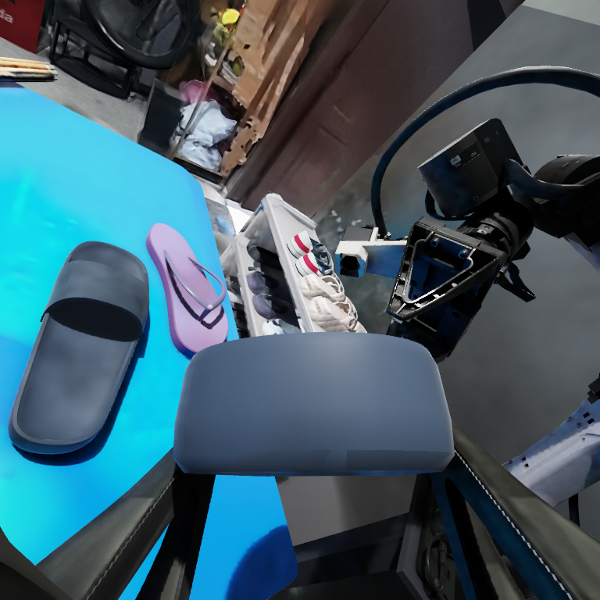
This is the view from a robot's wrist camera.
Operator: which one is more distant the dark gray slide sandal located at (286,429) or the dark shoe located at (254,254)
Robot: The farther one is the dark shoe.
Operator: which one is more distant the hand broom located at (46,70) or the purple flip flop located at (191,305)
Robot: The farther one is the hand broom.
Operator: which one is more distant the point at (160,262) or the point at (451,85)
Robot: The farther one is the point at (451,85).
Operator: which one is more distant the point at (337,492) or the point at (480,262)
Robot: The farther one is the point at (337,492).
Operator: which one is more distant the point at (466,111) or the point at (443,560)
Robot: The farther one is the point at (466,111).
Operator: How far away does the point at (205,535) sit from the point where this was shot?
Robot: Approximately 30.0 centimeters.
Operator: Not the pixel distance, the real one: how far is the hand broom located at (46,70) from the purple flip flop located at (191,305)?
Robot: I'd say 54.8 centimeters.
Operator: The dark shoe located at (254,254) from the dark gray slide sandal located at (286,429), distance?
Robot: Close to 114.8 centimeters.
